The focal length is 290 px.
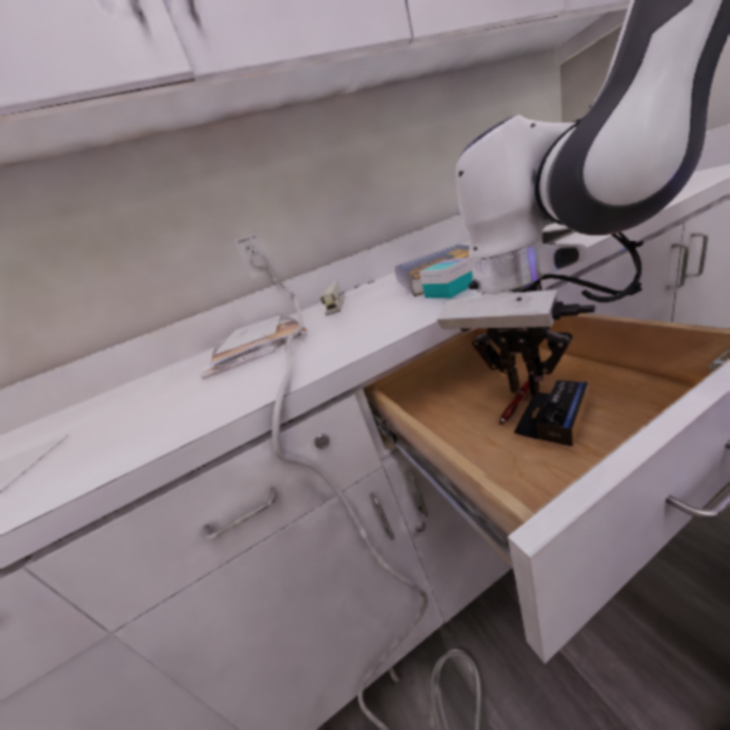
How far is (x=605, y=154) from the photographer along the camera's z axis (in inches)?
9.06

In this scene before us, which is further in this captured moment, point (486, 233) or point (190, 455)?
point (190, 455)

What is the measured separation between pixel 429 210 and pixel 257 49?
0.71 meters

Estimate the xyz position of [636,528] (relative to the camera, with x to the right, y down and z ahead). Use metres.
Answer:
(0.241, 0.145, 0.261)

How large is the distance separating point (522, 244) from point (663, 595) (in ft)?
3.32

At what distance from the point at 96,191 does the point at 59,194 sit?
0.239 ft

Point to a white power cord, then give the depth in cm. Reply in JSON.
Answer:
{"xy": [281, 397], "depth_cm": 40.3}

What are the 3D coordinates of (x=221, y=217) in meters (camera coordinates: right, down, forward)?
(-0.405, -0.417, 0.834)

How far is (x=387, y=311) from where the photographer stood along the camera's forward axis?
0.63 metres

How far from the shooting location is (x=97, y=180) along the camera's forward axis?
0.71 meters

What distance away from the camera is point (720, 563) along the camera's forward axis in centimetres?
76.7

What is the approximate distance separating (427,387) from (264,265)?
0.62 m

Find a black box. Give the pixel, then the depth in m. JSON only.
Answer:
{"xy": [565, 408], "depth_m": 0.402}

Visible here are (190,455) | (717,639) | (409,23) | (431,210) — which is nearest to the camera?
(190,455)

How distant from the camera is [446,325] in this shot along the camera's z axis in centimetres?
39.3

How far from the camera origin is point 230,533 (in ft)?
1.45

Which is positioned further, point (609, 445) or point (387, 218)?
point (387, 218)

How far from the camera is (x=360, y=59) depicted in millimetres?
722

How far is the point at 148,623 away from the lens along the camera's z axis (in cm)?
43.0
